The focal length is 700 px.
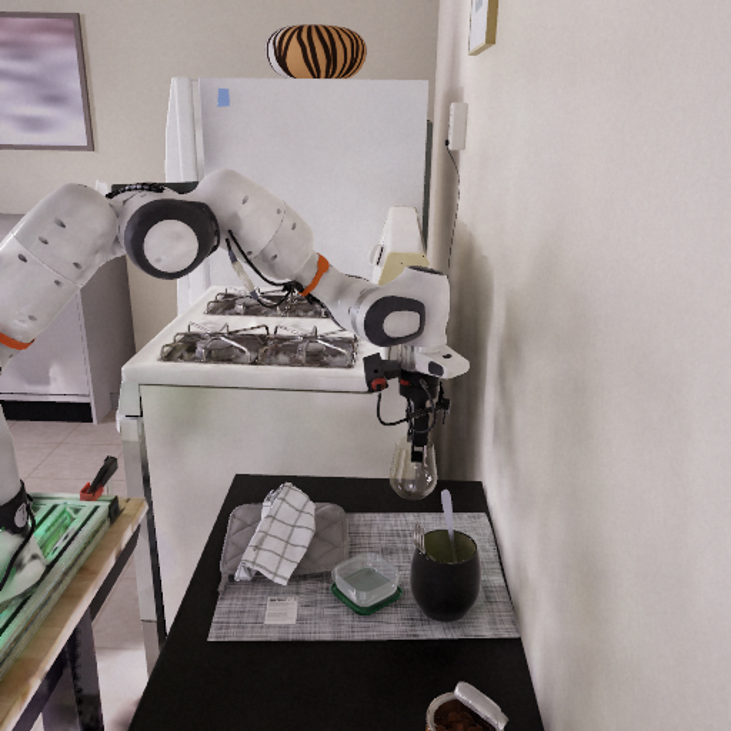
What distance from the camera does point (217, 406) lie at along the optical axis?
1.51m

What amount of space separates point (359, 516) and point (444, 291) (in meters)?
0.44

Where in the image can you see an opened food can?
[484,711]

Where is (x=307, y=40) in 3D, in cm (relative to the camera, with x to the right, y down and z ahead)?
(-17.9, -100.5, 215.4)

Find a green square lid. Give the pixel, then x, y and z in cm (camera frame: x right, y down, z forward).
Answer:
(366, 611), at (0.1, 36.4, 102.8)

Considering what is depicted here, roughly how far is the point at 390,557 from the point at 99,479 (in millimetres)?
565

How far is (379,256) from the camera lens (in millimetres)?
1656

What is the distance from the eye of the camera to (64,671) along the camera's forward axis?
1.07 meters

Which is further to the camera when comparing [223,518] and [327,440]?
[327,440]

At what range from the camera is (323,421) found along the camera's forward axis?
1515 mm

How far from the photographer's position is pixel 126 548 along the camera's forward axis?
1.29m

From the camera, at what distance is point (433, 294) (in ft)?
3.84

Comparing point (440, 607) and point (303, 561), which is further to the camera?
point (303, 561)

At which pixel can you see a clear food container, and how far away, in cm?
(364, 587), 107.7 cm

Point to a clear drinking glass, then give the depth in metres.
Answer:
(407,471), 1.280 metres

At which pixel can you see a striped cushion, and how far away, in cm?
(326,60), 217.7 cm

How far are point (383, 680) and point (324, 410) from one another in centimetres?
68.1

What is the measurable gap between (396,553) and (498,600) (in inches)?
7.55

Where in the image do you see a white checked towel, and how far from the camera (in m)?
(271,556), 1.089 m

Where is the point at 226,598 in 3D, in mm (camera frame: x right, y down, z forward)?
(-211, 354, 1057)

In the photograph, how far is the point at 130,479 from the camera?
1.59m

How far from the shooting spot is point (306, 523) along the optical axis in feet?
3.84

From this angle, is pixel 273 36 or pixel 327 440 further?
pixel 273 36
